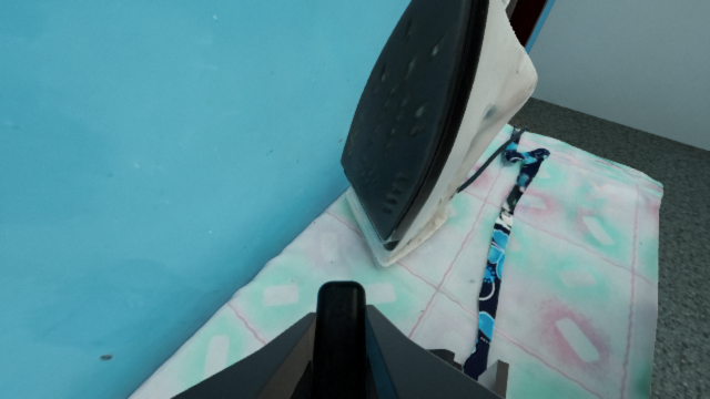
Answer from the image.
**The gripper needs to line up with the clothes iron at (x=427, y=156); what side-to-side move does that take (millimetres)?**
Something like 55 millimetres right.

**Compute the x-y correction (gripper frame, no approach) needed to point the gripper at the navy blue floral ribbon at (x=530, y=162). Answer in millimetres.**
It's 279 millimetres right and 42 millimetres up.

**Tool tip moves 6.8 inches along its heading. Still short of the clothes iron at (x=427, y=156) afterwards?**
No

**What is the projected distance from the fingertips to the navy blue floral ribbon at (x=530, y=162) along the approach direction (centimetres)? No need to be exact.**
About 32 centimetres.

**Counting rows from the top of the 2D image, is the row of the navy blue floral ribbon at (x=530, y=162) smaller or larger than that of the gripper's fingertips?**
The row number is smaller for the navy blue floral ribbon at (x=530, y=162).

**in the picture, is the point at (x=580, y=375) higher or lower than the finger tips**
The point at (x=580, y=375) is lower in the picture.

